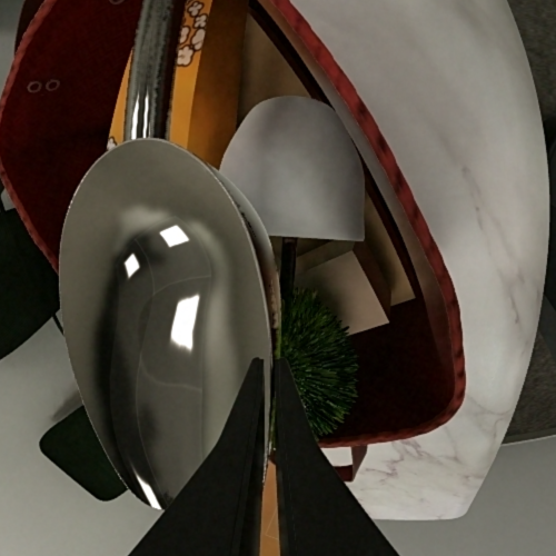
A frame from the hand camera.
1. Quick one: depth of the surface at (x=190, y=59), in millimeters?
148mm
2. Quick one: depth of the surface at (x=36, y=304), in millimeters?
745mm
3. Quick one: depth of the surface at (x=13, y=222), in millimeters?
682mm
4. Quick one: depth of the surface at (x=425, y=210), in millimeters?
248mm
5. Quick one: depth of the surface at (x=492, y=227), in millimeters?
229mm
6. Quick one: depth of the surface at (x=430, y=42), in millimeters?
173mm
